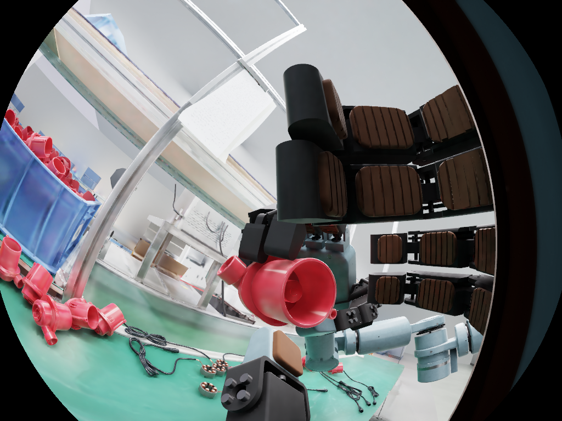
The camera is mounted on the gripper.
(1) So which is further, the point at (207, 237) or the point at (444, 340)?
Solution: The point at (207, 237) is further away.
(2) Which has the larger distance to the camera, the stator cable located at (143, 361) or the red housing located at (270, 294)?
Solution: The stator cable, by depth.
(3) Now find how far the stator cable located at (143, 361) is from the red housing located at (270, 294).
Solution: That's roughly 33.9 cm.
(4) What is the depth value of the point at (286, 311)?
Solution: It's about 10.2 cm away.
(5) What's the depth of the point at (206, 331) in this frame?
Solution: It's roughly 63.3 cm from the lens.
